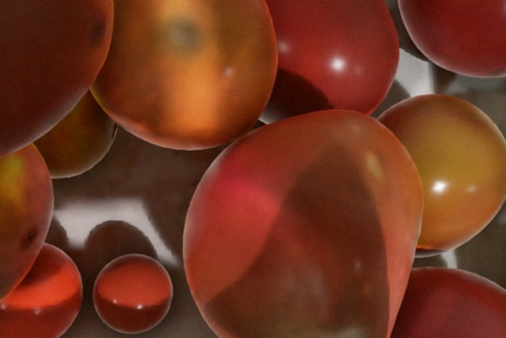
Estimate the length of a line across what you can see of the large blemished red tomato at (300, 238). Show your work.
True size ≈ 6.6 cm
Endpoints: (188, 208), (411, 269)
Size in the image = sqrt((411 - 188)^2 + (269 - 208)^2) = 231 px
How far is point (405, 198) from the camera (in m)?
0.117
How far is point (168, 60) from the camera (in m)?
0.123
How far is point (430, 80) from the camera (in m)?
0.238
